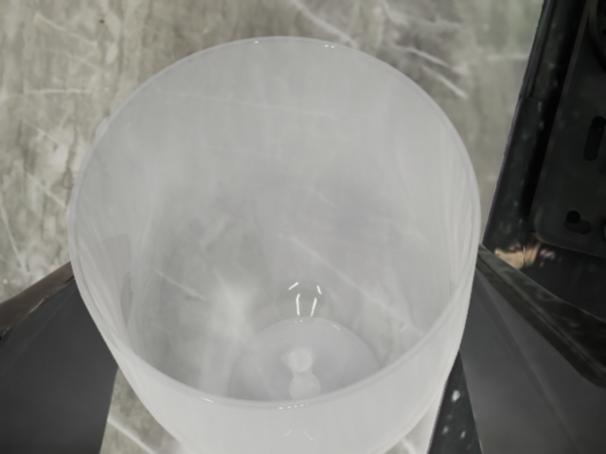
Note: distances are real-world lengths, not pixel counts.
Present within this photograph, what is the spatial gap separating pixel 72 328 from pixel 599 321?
90 millimetres

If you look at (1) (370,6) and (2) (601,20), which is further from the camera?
(1) (370,6)

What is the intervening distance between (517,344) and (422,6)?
0.712ft

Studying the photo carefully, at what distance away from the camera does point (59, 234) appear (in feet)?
1.00

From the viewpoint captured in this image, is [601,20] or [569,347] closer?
[569,347]

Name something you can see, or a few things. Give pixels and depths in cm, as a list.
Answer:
- clear wine glass [213,207]: 16.3 cm

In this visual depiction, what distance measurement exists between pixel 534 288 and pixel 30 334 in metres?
0.09

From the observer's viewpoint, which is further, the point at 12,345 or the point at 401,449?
the point at 401,449

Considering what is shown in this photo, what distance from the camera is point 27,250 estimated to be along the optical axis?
1.007 ft

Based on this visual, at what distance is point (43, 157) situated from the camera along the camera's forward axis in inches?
12.02

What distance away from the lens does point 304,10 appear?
0.945 feet

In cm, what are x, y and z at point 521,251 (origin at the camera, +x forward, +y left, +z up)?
(27.5, -9.8, -1.1)

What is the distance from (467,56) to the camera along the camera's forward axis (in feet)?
0.92

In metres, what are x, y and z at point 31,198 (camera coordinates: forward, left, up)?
(0.306, 0.135, 0.014)

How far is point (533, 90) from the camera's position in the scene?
27.5 cm

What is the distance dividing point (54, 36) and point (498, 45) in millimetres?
213

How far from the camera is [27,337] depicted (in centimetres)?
9.7

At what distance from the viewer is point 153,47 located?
0.976ft
